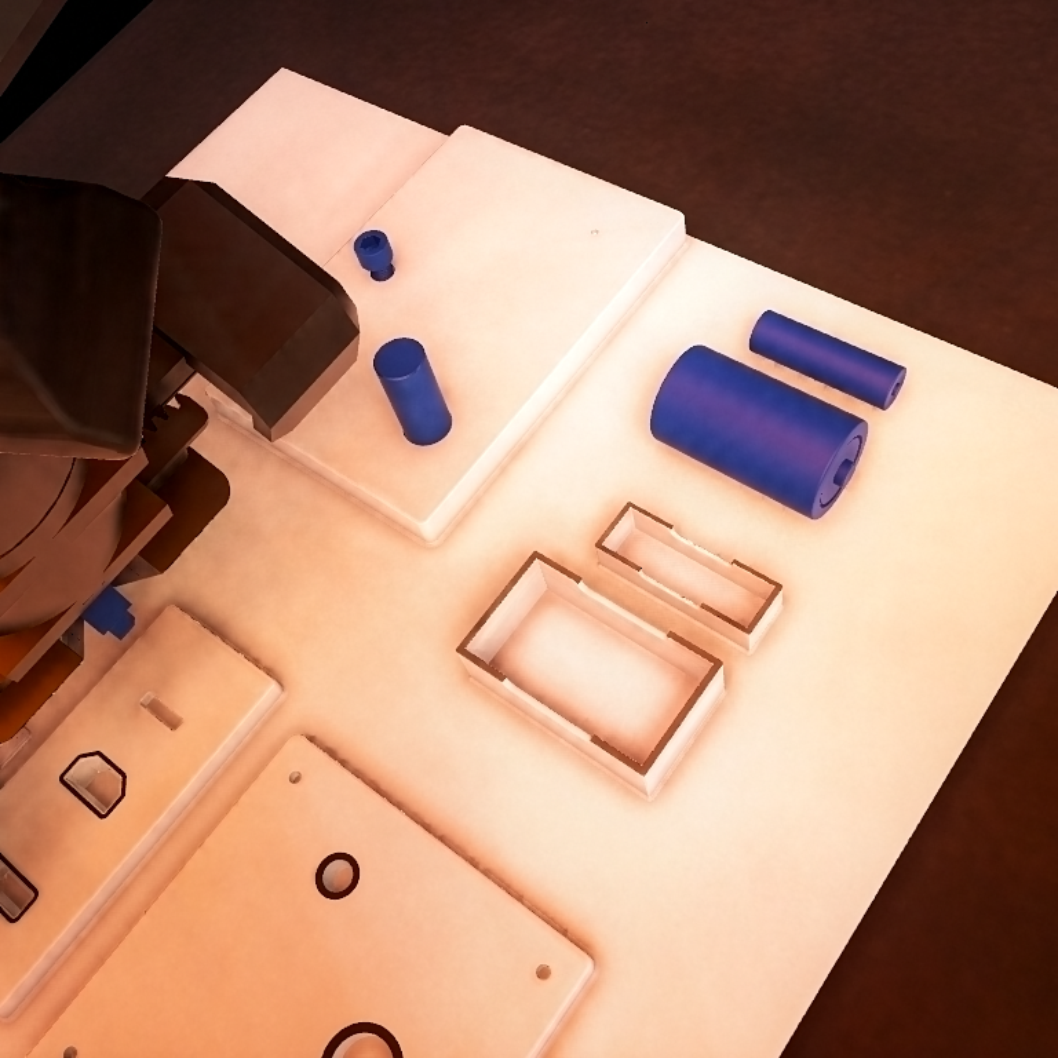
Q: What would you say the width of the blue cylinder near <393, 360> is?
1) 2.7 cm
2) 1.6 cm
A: 2)
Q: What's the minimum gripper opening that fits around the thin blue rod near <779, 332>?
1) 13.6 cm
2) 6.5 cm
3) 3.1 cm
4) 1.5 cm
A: 4)
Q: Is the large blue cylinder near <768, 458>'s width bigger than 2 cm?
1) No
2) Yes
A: 2)
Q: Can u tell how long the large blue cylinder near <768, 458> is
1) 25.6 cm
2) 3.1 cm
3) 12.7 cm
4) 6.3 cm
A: 4)
